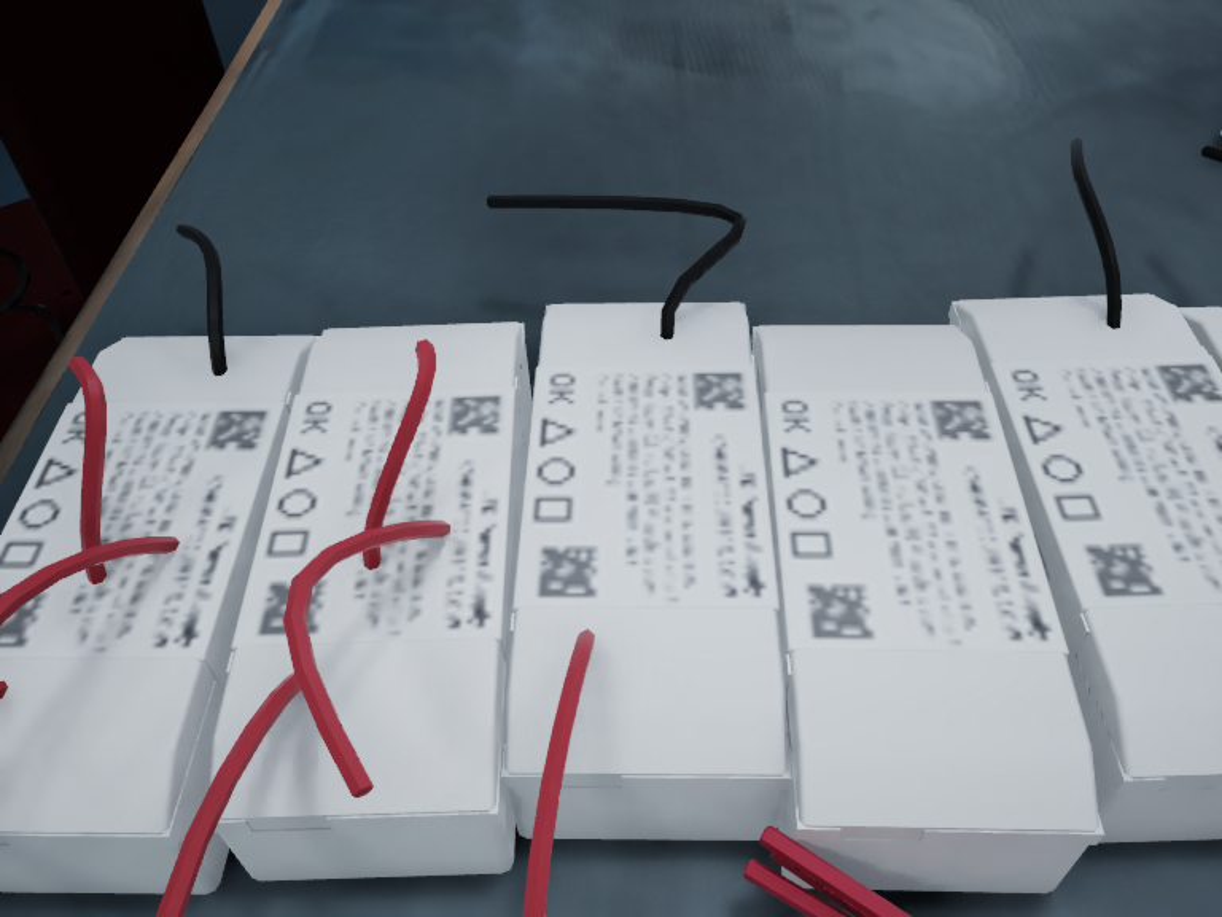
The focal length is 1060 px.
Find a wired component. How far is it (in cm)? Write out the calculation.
Location: (411, 470)
Opposite edges: (335, 878), (357, 328)
Apparent span = √((357 − 335)² + (878 − 328)²) = 550 px
Physical span ≈ 8.6 cm
Distance from the camera = focal length × physical span ÷ apparent span = 1060 × 8.6 ÷ 550 = 16.6 cm
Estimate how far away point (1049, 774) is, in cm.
12.4
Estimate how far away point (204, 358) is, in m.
0.175
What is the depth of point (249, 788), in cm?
12.8
